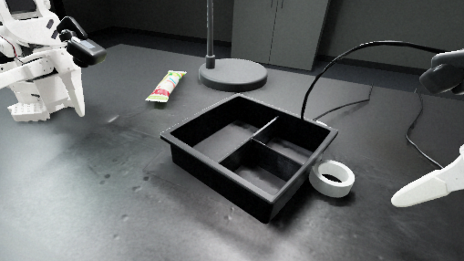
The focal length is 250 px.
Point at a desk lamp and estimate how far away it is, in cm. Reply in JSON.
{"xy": [223, 71], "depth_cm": 57.4}
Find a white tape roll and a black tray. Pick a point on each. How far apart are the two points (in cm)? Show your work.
White tape roll: at (320, 183), depth ≈ 30.4 cm
Black tray: at (264, 165), depth ≈ 33.4 cm
Offset in the image plane ≈ 6.3 cm
Depth offset = 33.4 - 30.4 = 3.0 cm
Straight-line distance = √(offset in the image plane² + depth offset²) = √(6.3² + 3.0²) = 7.0 cm
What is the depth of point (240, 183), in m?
0.255
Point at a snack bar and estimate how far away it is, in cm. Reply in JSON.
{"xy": [160, 92], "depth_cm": 48.5}
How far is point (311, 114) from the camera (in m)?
0.466
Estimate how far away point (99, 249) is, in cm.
24.5
